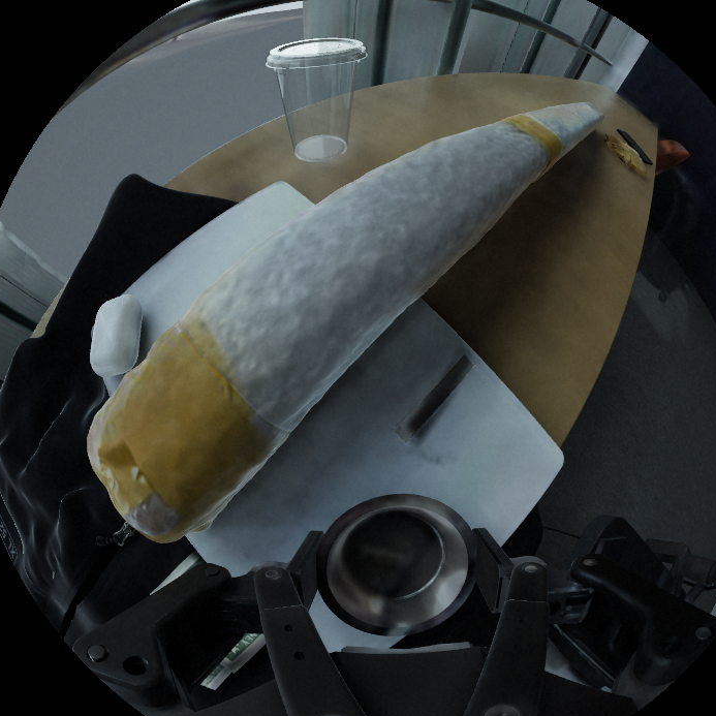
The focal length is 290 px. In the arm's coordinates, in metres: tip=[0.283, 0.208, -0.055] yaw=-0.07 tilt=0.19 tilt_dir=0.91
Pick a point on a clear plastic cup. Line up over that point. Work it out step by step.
Clear plastic cup: pixel (316, 138)
Where the gripper would land: (393, 535)
Gap right in the picture ≈ -0.067 m
Gap up in the picture ≈ 0.300 m
Picture right, in the arm's axes = (cos(yaw), sin(yaw)) = (cos(-0.07), sin(-0.07)) = (0.998, -0.070)
Picture up, in the arm's axes = (-sin(yaw), cos(yaw)) = (0.070, 0.998)
Move = gap right × picture right + gap up × picture up = -0.067 × (0.998, -0.070) + 0.300 × (0.070, 0.998) = (-0.046, 0.304) m
Target = tip + move = (0.283, 0.208) + (-0.046, 0.304) = (0.237, 0.512) m
Distance to move = √((-0.046)² + 0.304²) = 0.307 m
Lined up before moving (within 0.02 m)? 0.307 ≥ 0.02, so no
